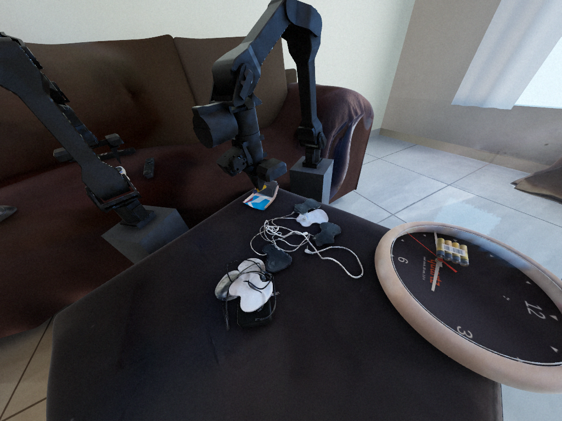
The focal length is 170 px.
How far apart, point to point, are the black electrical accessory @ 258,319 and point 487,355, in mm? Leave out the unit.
272

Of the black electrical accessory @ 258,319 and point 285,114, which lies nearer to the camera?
black electrical accessory @ 258,319

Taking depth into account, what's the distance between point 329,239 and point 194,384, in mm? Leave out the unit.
317

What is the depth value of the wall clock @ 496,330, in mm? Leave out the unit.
204

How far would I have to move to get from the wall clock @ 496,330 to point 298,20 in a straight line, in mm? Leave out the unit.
608

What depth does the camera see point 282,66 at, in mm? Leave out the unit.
1047

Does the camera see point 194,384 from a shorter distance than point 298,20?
yes

